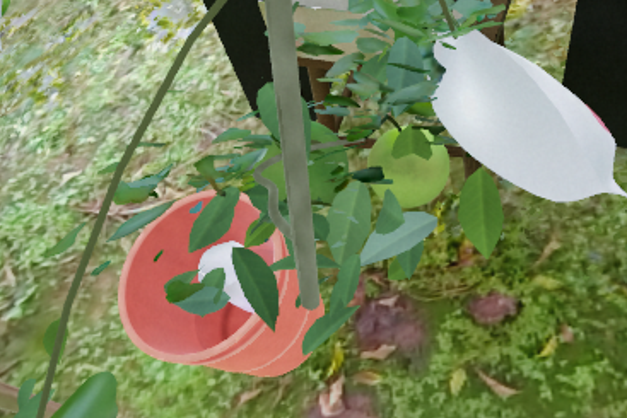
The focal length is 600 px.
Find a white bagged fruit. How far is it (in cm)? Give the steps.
Pixel: (474, 104)
Endpoints: (495, 172), (558, 83)
Apparent size = sqrt((558 - 495)^2 + (172 - 83)^2) = 109 px
Physical size ≈ 6.2 cm
Depth = focal length * physical size / apparent size = 600 * 6.2 / 109 = 34.1 cm
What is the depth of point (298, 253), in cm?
14.9
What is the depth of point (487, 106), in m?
0.318
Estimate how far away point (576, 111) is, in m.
0.322
